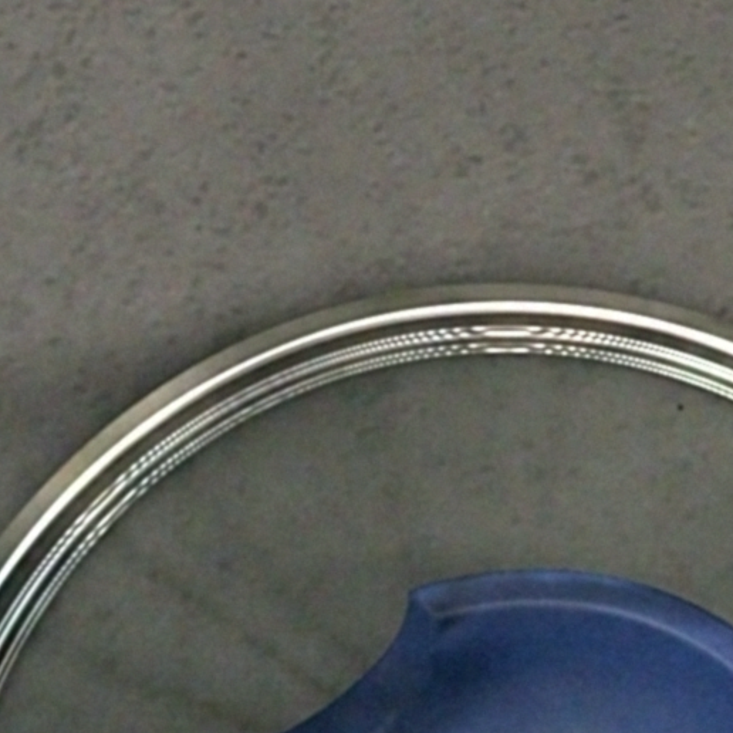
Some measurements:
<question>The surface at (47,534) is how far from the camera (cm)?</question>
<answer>The surface at (47,534) sits about 13.2 centimeters away.</answer>
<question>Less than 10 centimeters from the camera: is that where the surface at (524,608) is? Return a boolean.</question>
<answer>True</answer>
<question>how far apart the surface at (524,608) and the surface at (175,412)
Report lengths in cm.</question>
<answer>I'd say 7.6 centimeters.</answer>
